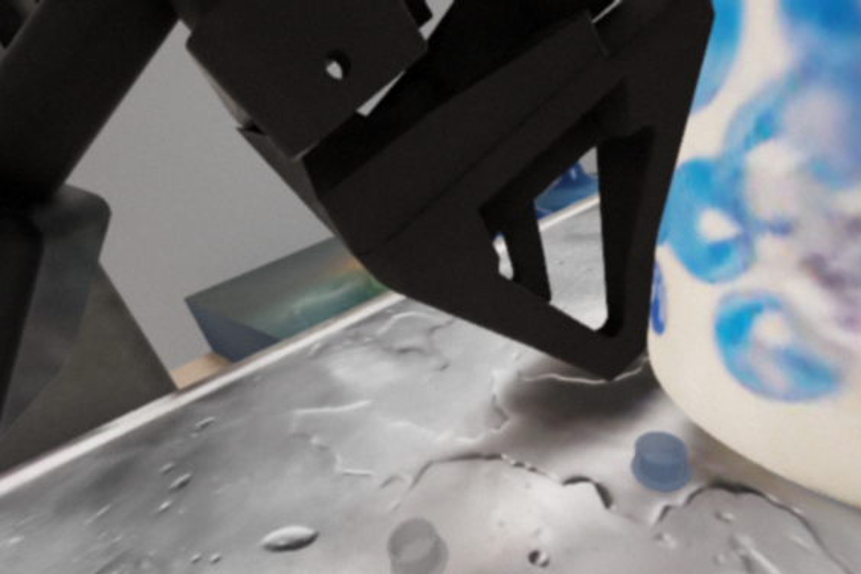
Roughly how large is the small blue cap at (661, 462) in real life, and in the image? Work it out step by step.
Real size ≈ 2.4 cm
Edges: (661, 432), (661, 491)
Size in the image = 491 − 432 = 59 px
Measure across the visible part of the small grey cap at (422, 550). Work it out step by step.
Real size ≈ 2.1 cm
Edges: (391, 566), (442, 540)
Size in the image = √((442 − 391)² + (566 − 540)²) = 57 px
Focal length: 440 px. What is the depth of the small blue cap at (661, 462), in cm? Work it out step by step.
Distance from the camera = focal length × real size ÷ size in the image = 440 × 2.4 ÷ 59 = 17.9 cm
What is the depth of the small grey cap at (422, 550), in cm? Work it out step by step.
Distance from the camera = focal length × real size ÷ size in the image = 440 × 2.1 ÷ 57 = 16.2 cm
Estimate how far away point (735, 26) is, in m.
0.118
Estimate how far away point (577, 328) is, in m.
0.098
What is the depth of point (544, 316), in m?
0.088
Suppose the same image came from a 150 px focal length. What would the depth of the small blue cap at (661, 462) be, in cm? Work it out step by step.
Distance from the camera = focal length × real size ÷ size in the image = 150 × 2.4 ÷ 59 = 6.1 cm
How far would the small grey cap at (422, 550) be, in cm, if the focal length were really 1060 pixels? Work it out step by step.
Distance from the camera = focal length × real size ÷ size in the image = 1060 × 2.1 ÷ 57 = 39.1 cm
